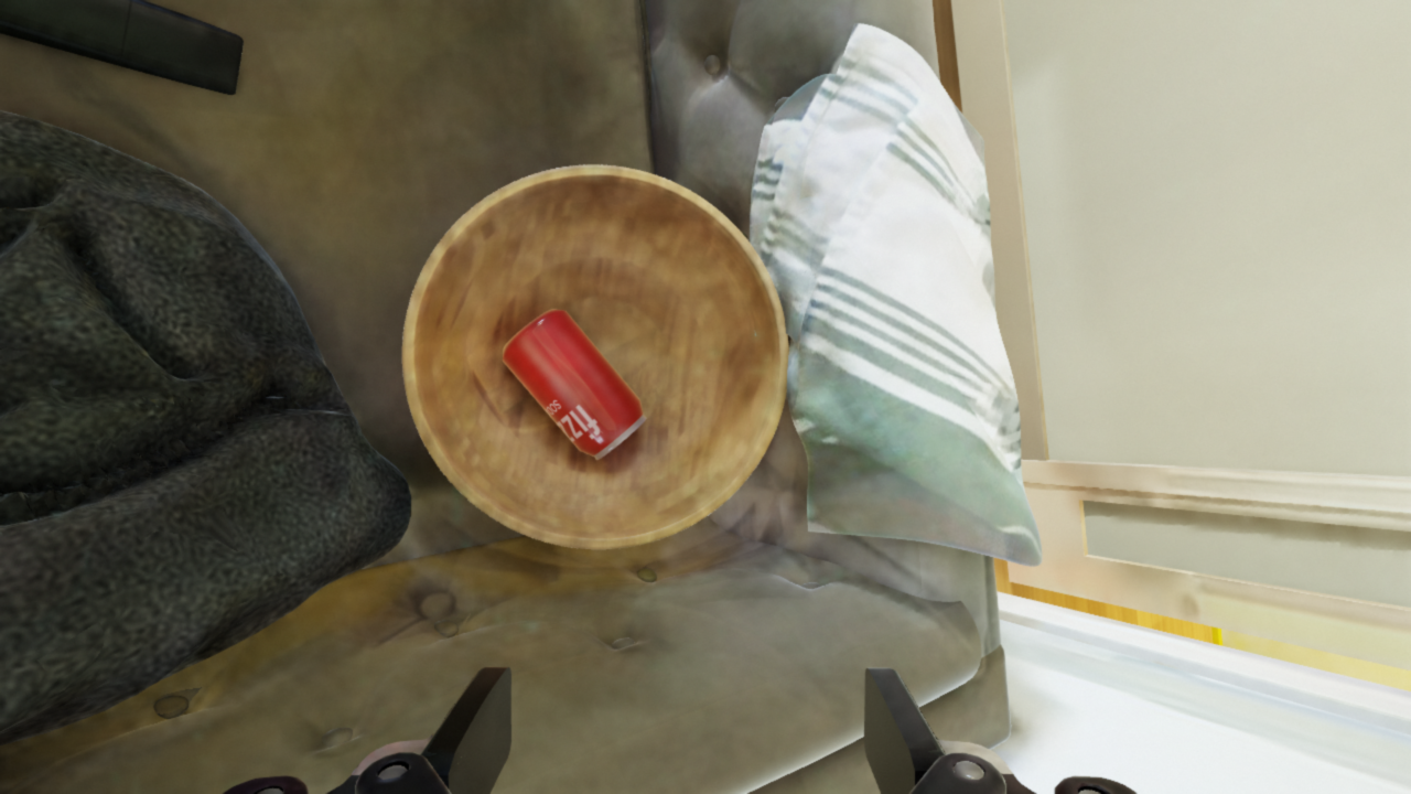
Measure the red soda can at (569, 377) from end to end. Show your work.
Real span ≈ 11.9 cm
Endpoints: (525, 326), (623, 440)
Apparent span = sqrt((623 - 525)^2 + (440 - 326)^2) = 150 px
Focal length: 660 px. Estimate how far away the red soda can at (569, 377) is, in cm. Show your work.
Distance from the camera = focal length * real span / apparent span = 660 * 11.9 / 150 = 52.4 cm
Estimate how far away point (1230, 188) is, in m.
1.21
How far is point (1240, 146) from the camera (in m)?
1.19
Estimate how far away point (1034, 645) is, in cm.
71.4
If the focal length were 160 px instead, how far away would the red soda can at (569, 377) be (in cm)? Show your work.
Distance from the camera = focal length * real span / apparent span = 160 * 11.9 / 150 = 12.7 cm
